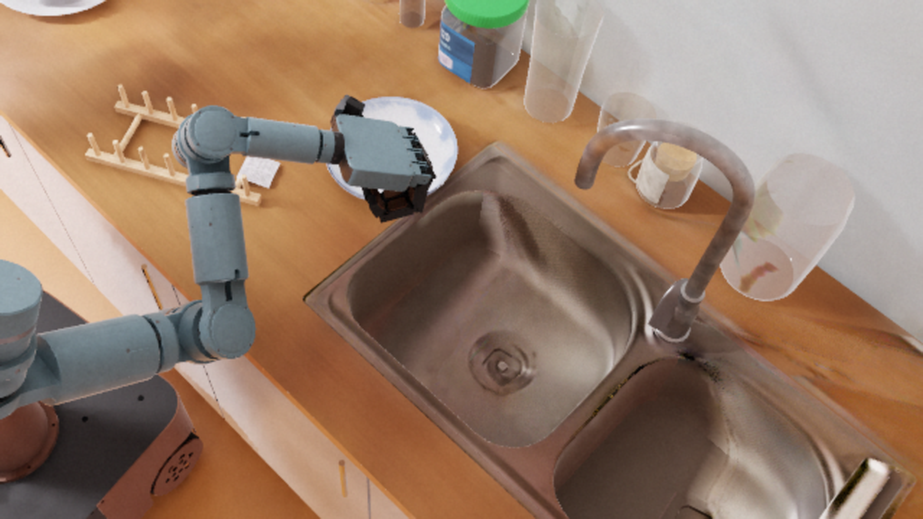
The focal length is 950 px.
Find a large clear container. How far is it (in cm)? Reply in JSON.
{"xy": [788, 251], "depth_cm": 130.4}
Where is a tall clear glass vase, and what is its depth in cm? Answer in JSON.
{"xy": [557, 51], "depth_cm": 142.7}
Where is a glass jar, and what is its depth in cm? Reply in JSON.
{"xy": [659, 175], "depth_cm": 144.5}
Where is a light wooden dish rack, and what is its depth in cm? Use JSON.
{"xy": [120, 107], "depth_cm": 152.1}
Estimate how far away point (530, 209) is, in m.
1.502
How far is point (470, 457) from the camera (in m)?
1.275
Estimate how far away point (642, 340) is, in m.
1.385
